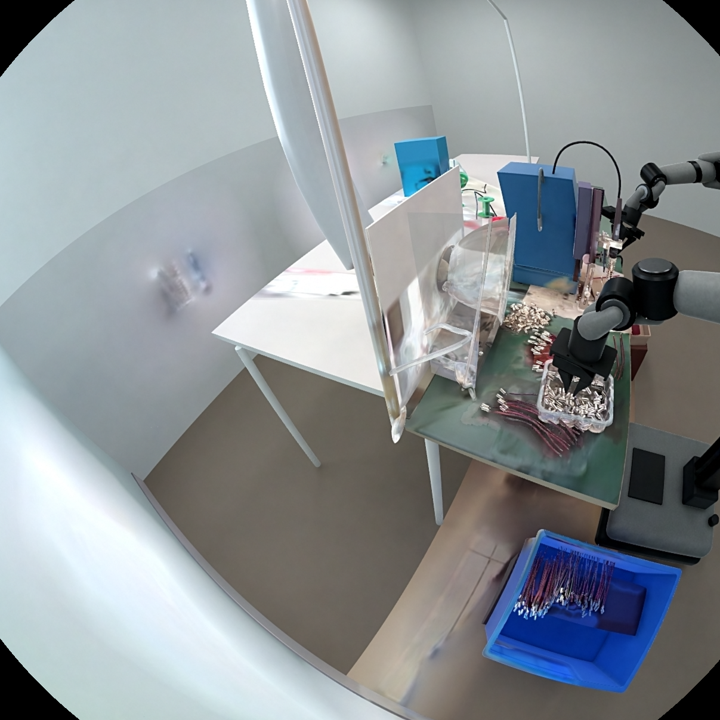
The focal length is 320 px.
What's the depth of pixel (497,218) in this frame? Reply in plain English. That's 1.026 m.
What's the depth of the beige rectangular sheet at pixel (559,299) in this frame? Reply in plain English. That's 0.682 m.
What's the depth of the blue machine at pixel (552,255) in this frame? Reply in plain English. That's 0.645 m.
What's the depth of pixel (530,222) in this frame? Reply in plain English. That's 0.626 m.
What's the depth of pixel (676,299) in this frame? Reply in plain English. That's 0.226 m.
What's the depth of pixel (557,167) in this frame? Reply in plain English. That's 0.588 m.
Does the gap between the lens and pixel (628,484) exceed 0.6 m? Yes
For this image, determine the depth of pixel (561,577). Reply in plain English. It's roughly 0.548 m from the lens.
